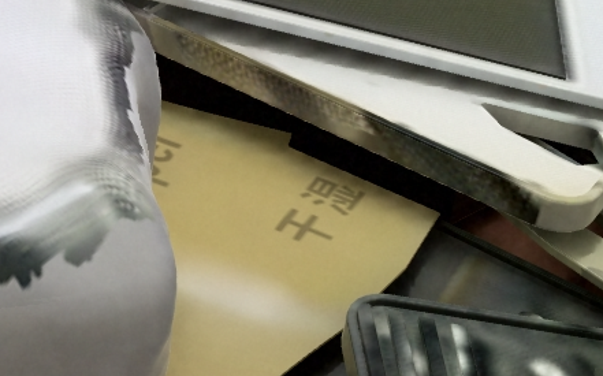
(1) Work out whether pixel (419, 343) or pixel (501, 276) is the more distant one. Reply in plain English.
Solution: In this photo, of pixel (419, 343) and pixel (501, 276), the more distant one is pixel (501, 276).
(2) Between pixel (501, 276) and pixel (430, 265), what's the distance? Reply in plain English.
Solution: The 3D distance between pixel (501, 276) and pixel (430, 265) comes to 0.012m.
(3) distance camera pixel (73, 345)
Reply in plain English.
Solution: Looking through the camera, pixel (73, 345) is about 0.230m away.
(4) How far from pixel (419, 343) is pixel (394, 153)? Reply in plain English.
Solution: Straight-line distance, pixel (394, 153) to pixel (419, 343): 0.053m.
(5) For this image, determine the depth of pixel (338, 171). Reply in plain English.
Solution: From where the picture was taken, pixel (338, 171) is about 0.335m away.
